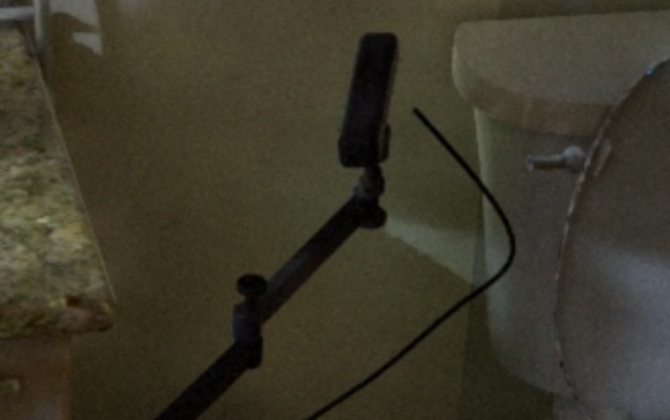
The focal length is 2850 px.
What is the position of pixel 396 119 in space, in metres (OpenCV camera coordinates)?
(0.067, -0.099, 3.133)

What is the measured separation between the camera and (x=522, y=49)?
118.35 inches

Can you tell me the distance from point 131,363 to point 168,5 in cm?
45.3

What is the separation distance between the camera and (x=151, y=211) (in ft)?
10.226

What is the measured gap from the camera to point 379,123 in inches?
90.29

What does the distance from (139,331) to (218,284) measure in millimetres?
104

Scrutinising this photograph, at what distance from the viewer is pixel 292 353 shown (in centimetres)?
326.4

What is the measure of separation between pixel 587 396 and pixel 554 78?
13.43 inches

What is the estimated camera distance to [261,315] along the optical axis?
7.265 feet

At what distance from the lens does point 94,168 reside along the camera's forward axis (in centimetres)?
307.1

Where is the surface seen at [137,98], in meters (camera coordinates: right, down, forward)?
(-0.210, -0.118, 3.039)

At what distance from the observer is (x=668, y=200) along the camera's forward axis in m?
2.961

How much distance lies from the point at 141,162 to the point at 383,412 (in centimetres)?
47.1

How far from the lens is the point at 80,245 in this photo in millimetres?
2543

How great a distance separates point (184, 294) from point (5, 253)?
67.5 centimetres

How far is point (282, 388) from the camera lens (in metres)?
3.286

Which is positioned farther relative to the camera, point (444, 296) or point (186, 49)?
point (444, 296)

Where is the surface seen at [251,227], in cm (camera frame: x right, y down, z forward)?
(-9.2, 1.9, 316.0)

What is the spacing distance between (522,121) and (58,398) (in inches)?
25.20
